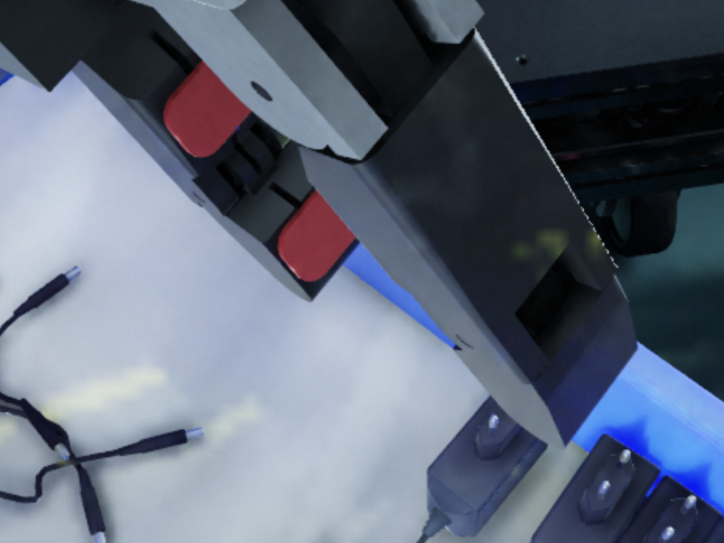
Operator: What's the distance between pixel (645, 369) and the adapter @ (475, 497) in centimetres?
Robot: roughly 10 cm
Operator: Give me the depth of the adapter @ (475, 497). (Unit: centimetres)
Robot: The adapter @ (475, 497) sits about 52 cm away.
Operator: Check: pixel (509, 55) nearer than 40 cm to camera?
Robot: No.
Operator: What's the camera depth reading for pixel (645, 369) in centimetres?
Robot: Around 49 cm.
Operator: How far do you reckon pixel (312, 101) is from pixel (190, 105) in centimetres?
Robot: It comes to 13 cm.
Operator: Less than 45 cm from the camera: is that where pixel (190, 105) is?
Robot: Yes.
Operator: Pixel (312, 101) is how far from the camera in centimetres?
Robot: Close to 20 cm.
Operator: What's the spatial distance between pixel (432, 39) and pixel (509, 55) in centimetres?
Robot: 60 cm
